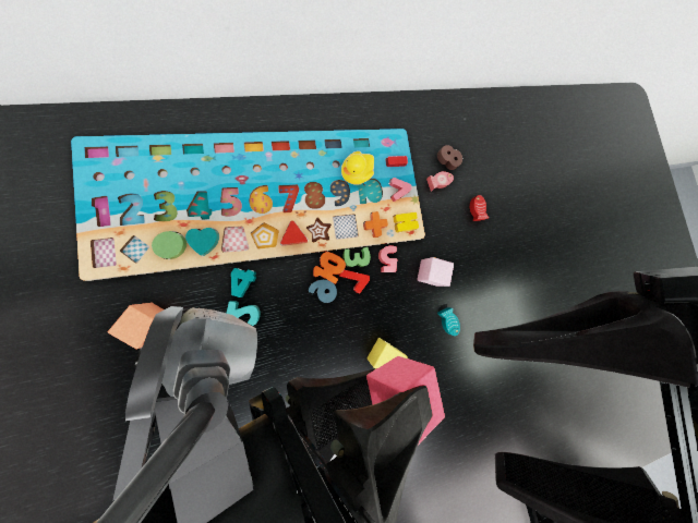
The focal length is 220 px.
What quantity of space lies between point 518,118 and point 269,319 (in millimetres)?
547

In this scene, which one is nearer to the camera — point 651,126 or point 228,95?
point 228,95

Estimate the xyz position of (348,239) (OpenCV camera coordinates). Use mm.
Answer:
(-1, -32, 322)

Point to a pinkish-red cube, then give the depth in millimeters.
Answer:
(398,374), 153 millimeters

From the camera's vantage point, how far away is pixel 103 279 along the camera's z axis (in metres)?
0.270

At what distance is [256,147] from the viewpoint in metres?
0.316

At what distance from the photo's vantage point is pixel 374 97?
359 millimetres

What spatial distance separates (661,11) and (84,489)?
1.007 m

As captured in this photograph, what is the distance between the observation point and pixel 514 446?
13.44 inches

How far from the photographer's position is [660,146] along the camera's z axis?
0.465m

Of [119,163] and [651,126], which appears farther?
[651,126]

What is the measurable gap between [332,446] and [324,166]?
0.318 meters

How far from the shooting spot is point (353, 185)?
0.331 m

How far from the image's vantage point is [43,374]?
0.251 meters

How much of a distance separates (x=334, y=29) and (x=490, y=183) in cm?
32.0

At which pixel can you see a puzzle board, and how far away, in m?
(180, 174), 0.291 m

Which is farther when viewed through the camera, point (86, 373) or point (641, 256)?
point (641, 256)

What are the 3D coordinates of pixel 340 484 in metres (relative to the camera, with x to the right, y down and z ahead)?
(-0.003, 0.091, 0.091)

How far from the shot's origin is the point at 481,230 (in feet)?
1.212
